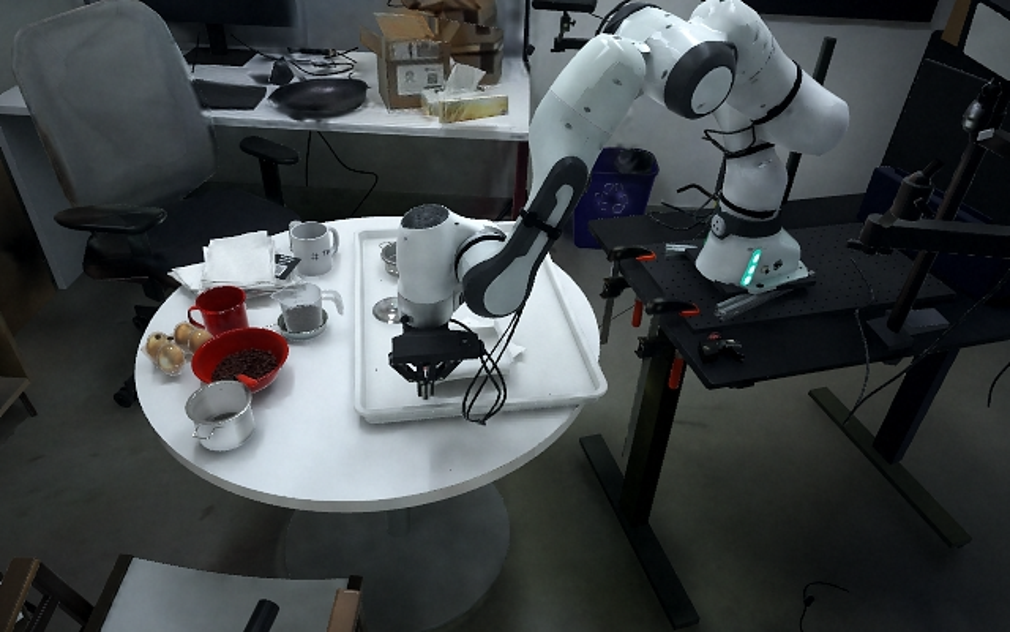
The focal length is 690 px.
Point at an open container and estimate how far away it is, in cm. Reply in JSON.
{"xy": [228, 402], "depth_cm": 117.3}
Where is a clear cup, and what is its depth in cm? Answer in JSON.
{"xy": [308, 299], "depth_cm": 139.0}
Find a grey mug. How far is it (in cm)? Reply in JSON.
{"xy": [311, 244], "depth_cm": 149.3}
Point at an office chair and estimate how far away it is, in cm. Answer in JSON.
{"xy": [136, 180], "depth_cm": 214.8}
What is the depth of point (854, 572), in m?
1.81
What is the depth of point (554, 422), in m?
1.21
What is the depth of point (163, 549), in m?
1.78
